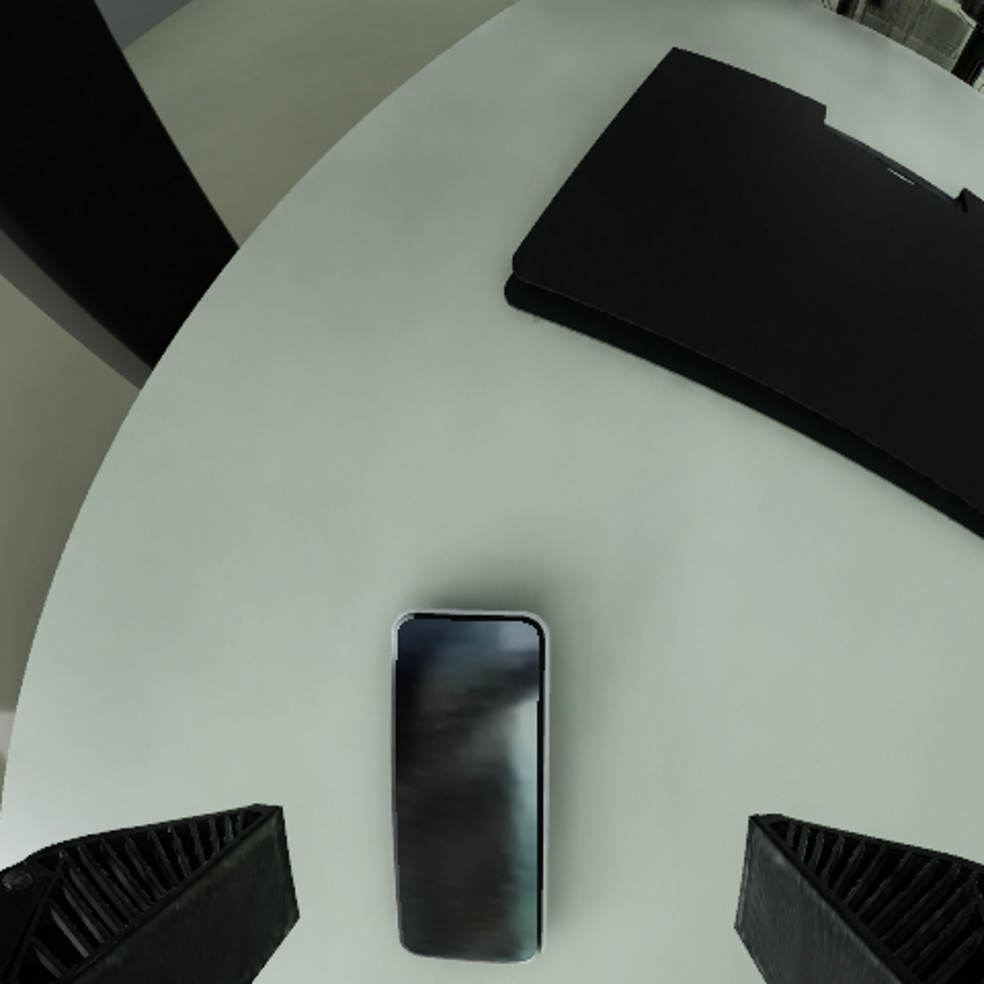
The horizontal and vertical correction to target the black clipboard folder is 11.4 cm right and 17.5 cm up.
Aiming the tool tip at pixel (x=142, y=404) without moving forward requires 18.5 cm left and 12.4 cm up.
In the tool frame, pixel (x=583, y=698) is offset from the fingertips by 1.3 cm right, 1.4 cm up and 7.3 cm forward.
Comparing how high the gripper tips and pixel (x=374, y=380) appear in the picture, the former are lower.
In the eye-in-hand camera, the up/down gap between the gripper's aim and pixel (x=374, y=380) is 12.7 cm up.
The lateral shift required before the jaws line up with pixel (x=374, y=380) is 6.5 cm left.
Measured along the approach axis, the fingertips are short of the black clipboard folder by 8.3 cm.
